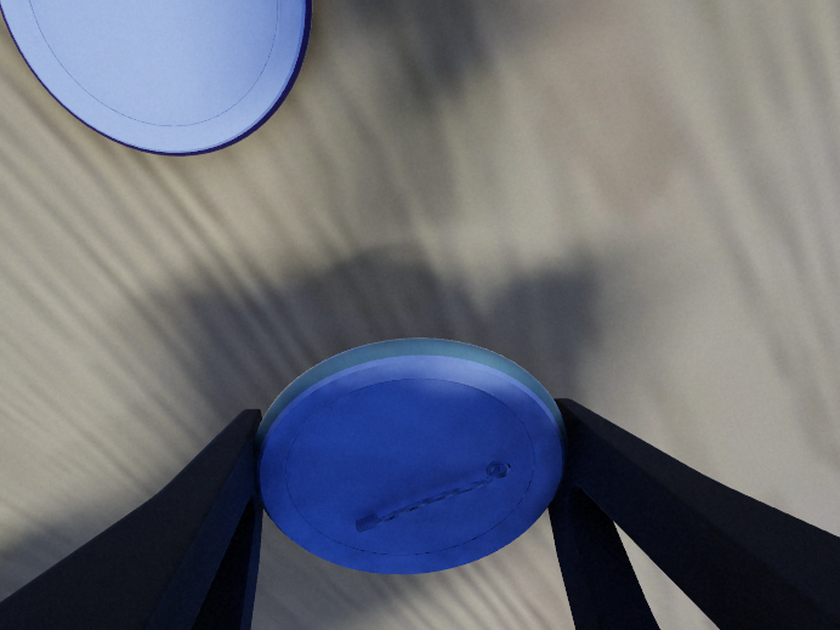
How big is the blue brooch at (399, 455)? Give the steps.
Actual span ≈ 4.8 cm
Edge pixels: (252, 455), (567, 455)
Span in pixels = 567 - 252 = 315 px
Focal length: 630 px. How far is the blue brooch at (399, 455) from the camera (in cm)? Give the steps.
Distance = focal length * actual span / span in pixels = 630 * 4.8 / 315 = 9.6 cm
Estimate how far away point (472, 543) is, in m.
0.108
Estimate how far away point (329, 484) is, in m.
0.100
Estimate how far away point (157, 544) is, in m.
0.063
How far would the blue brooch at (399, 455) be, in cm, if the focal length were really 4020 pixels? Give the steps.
Distance = focal length * actual span / span in pixels = 4020 * 4.8 / 315 = 61.3 cm
